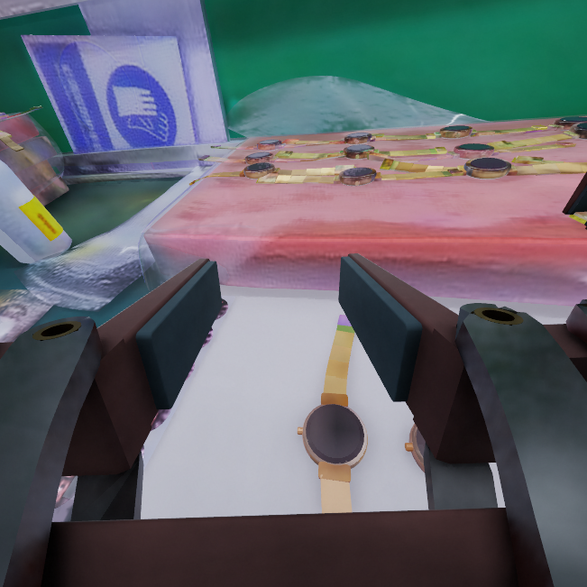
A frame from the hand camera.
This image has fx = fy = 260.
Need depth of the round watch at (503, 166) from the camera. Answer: 270 mm
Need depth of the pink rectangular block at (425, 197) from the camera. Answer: 258 mm
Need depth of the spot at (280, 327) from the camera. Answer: 233 mm
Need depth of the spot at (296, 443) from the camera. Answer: 160 mm
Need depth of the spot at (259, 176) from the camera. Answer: 324 mm
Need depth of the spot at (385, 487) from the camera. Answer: 140 mm
